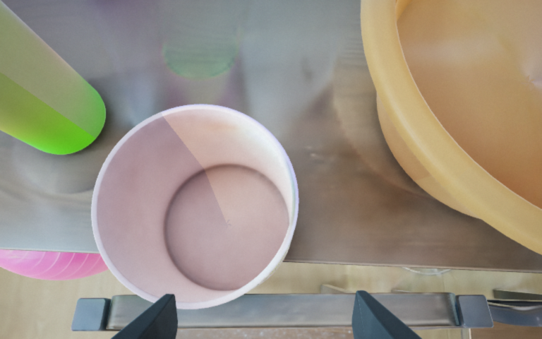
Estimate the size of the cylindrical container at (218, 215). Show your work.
True size ≈ 9.9 cm
Edges: (91, 206), (298, 206)
Size in pixels = 298 - 91 = 207 px
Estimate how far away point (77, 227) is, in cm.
28.2
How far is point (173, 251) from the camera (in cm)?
27.3
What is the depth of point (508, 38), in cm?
27.4
